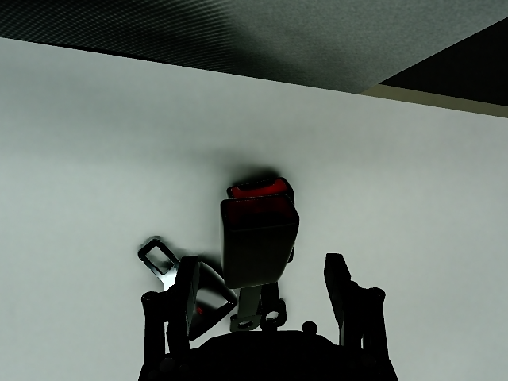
Q: I want to know the distance between the gripper fingertips and the spot at pixel (84, 294). Measure in cm. Digits only.
A: 17.5
Q: Let me know if the black seat belt buckle seen at (255, 259) or the spot at pixel (359, 60) is nearer to the fingertips.
A: black seat belt buckle seen at (255, 259)
